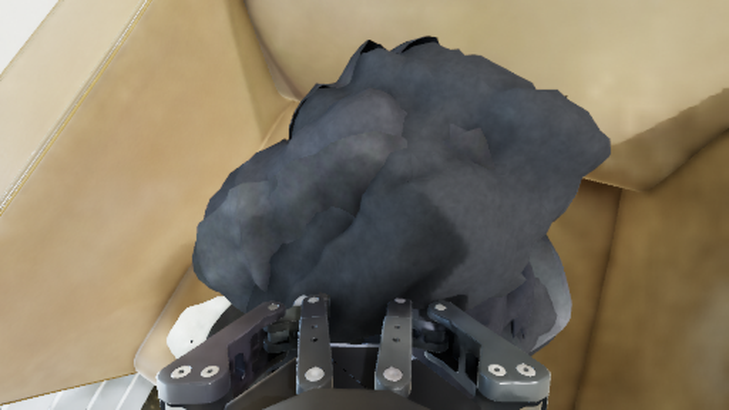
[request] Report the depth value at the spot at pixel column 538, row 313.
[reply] That's 26.7 cm.
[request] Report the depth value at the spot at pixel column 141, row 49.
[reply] That's 32.5 cm.
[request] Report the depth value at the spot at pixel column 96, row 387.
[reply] That's 58.7 cm.
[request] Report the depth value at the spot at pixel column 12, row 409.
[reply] That's 46.8 cm.
